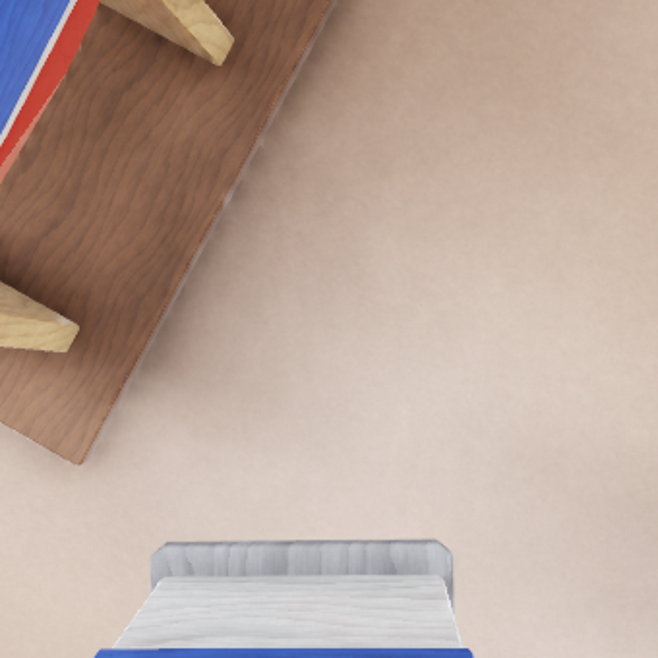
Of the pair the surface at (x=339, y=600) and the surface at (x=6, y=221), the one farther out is the surface at (x=6, y=221).
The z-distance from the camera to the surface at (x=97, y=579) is 15 in.
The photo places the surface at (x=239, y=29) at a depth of 14 in.
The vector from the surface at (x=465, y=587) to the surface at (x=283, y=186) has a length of 7 in.
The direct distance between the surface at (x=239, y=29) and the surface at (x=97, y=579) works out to 9 in.
